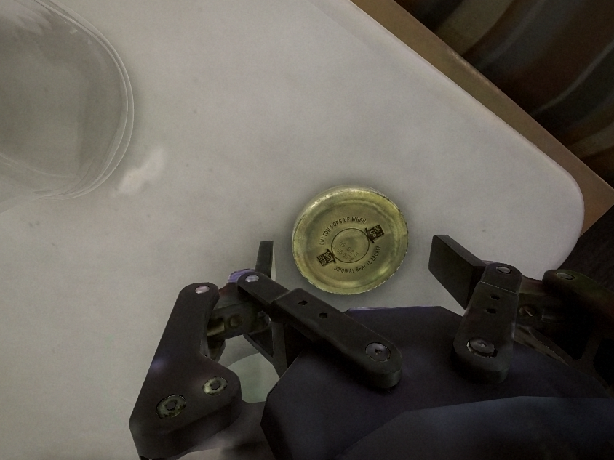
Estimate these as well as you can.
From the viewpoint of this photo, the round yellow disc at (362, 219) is 165 millimetres away.
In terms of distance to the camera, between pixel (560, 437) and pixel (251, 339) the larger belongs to pixel (251, 339).
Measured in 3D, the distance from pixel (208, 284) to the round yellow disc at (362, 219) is 90 millimetres.
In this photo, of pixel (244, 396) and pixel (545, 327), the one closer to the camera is pixel (545, 327).
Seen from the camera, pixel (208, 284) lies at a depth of 110 millimetres.
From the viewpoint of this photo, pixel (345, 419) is 65 millimetres away.
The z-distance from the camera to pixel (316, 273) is 175 millimetres.
